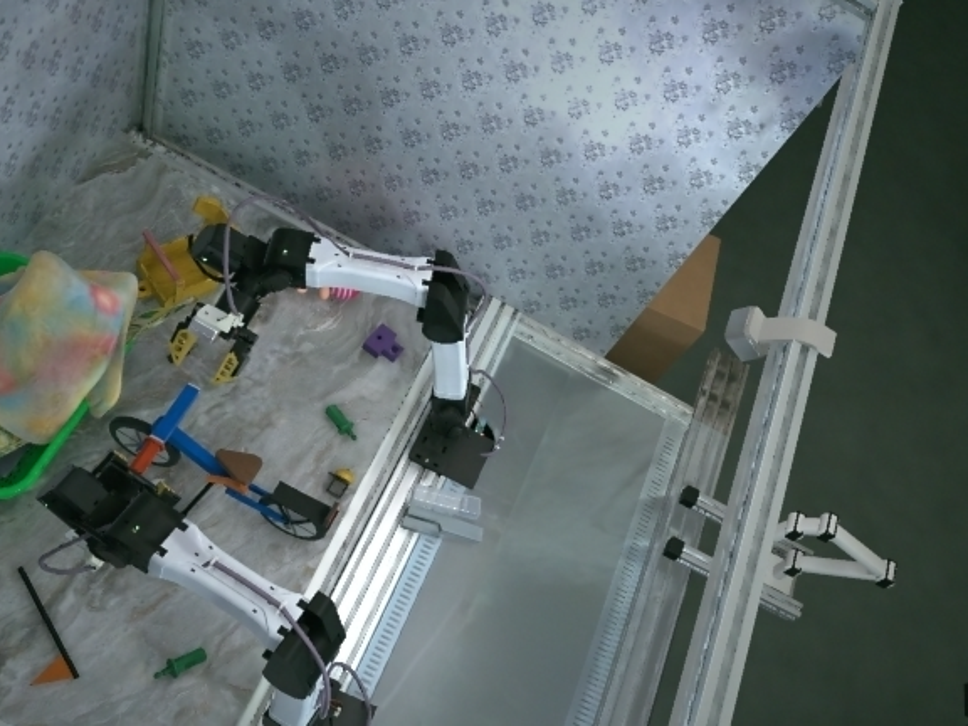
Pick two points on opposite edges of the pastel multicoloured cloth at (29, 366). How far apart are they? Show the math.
True span: about 28.1 cm
Opposite edges: (17, 436), (49, 252)
Span in the image = sqrt((49 - 17)^2 + (436 - 252)^2) = 187 px
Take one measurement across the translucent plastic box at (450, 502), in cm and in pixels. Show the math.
True span: about 12.6 cm
Opposite edges: (412, 494), (480, 509)
Span in the image = sqrt((480 - 412)^2 + (509 - 494)^2) = 70 px
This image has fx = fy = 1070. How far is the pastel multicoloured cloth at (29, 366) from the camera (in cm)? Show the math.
Depth = focal length * true span / span in the image = 1070 * 28.1 / 187 = 160.8 cm
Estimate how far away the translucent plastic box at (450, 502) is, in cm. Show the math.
Depth = focal length * true span / span in the image = 1070 * 12.6 / 70 = 192.6 cm
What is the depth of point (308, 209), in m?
2.155
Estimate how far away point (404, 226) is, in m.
2.105
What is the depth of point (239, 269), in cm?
161.6
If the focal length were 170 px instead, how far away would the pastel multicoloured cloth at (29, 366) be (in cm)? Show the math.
Depth = focal length * true span / span in the image = 170 * 28.1 / 187 = 25.5 cm
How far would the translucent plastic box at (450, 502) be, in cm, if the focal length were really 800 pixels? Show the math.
Depth = focal length * true span / span in the image = 800 * 12.6 / 70 = 144.0 cm
